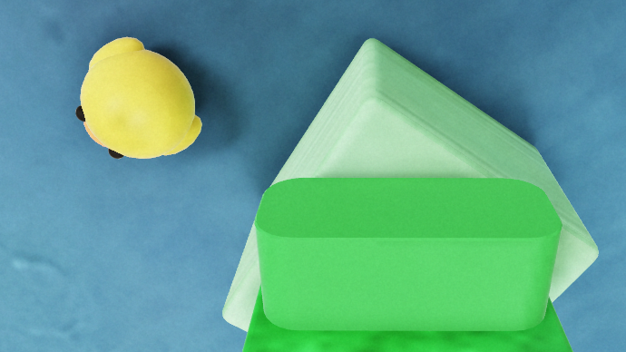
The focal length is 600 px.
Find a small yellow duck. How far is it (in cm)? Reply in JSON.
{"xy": [150, 109], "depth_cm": 16.7}
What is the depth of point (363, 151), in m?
0.132
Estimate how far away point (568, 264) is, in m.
0.148
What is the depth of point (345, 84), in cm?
17.2
